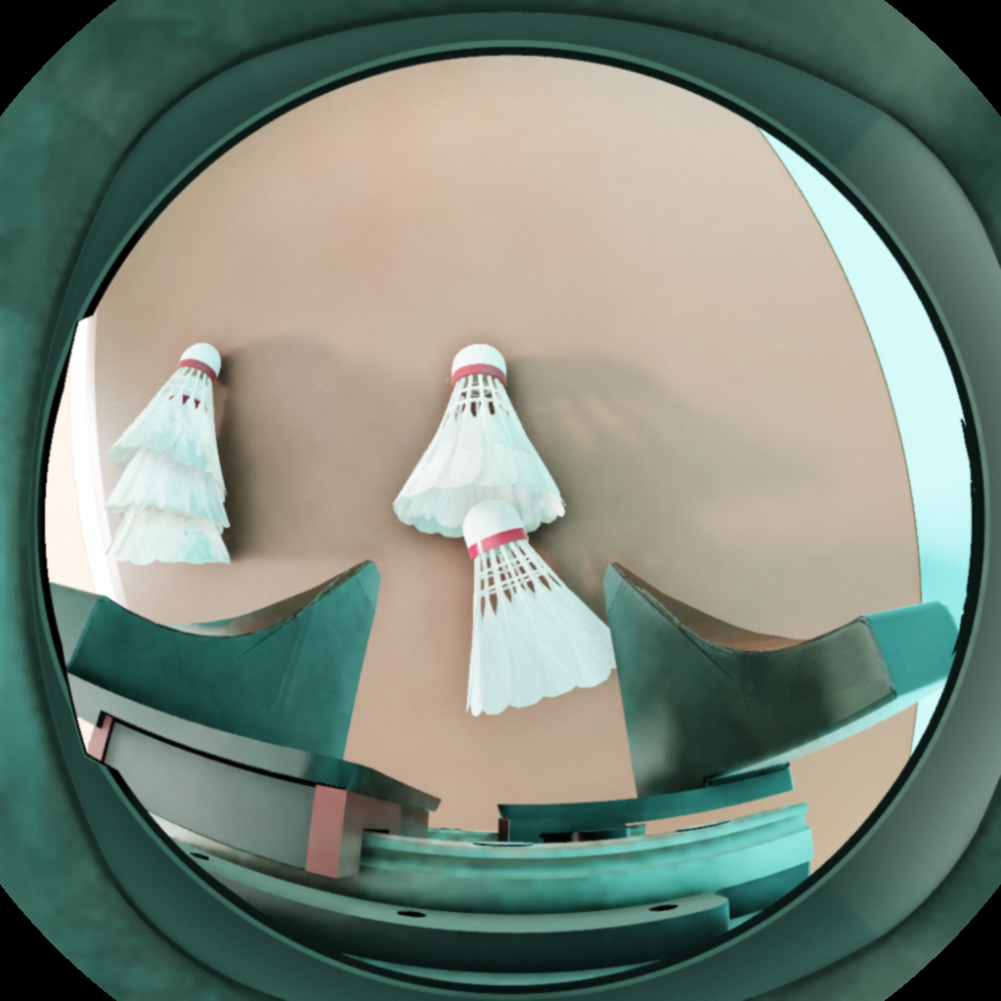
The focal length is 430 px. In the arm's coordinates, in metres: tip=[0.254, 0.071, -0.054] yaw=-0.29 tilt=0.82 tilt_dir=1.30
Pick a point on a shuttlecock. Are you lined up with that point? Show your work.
Shuttlecock: at (437, 503)
Where the gripper would land if lowered straight down: (491, 554)
Offset right in the image ≈ -0.023 m
Offset up in the image ≈ 0.018 m
Image right, in the arm's axes = (cos(yaw), sin(yaw)) = (cos(-0.29), sin(-0.29)) = (0.958, -0.286)
Image up, in the arm's axes = (-sin(yaw), cos(yaw)) = (0.286, 0.958)
Move = offset right × image right + offset up × image up = -0.023 × (0.958, -0.286) + 0.018 × (0.286, 0.958) = (-0.017, 0.024) m
Target = tip + move = (0.254, 0.071) + (-0.017, 0.024) = (0.237, 0.095) m
Length of the move = √((-0.017)² + 0.024²) = 0.029 m
Lined up (within 0.02 m)? 0.029 ≥ 0.02, so no
